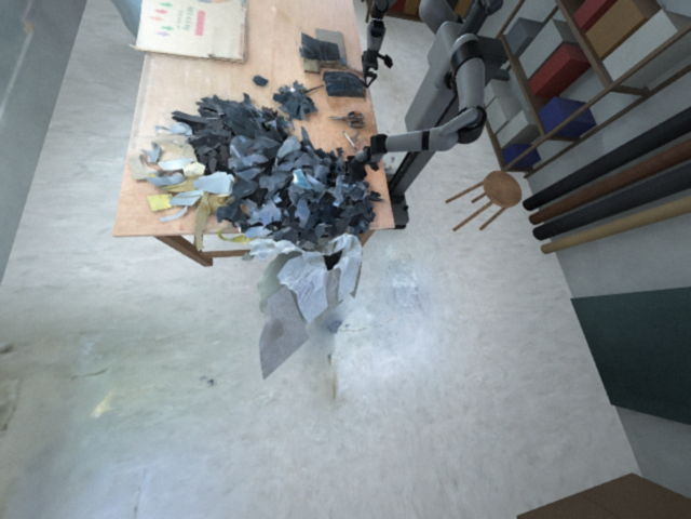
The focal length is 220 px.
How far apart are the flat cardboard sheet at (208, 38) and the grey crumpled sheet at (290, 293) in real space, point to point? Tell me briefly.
About 61.0 inches.
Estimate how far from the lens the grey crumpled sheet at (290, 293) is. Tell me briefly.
37.2 inches or so.
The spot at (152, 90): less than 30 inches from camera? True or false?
False
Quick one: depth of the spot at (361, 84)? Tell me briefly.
53.3 inches.
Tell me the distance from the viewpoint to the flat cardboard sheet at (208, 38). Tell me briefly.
Estimated at 49.4 inches.
